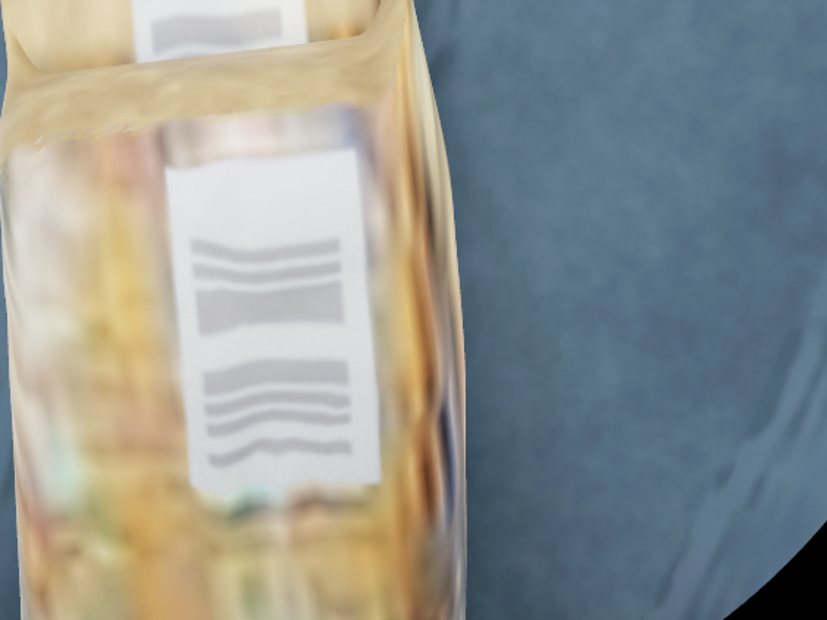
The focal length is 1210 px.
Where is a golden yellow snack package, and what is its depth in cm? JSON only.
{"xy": [293, 78], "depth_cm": 15.4}
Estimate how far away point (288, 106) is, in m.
0.149
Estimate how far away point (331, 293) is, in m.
0.147
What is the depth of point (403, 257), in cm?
14.8
